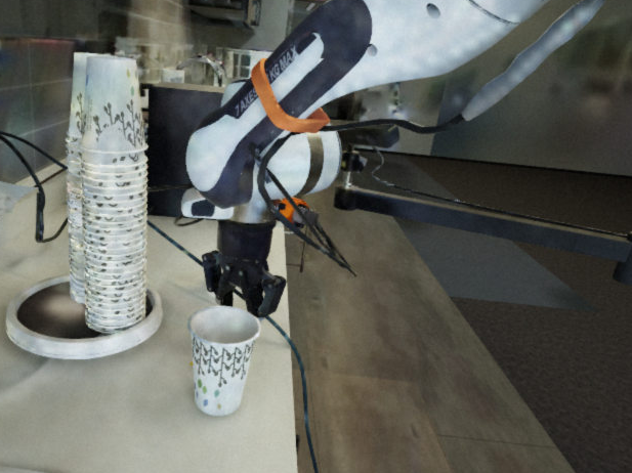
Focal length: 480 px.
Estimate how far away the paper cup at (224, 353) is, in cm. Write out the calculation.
Real size ~ 13.2 cm
Edge pixels: (224, 306), (224, 414)
Apparent size = 414 - 306 = 108 px
Depth = focal length * real size / apparent size = 480 * 13.2 / 108 = 58.7 cm
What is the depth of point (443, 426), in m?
1.871
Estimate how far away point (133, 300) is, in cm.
69.6
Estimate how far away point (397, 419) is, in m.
1.885
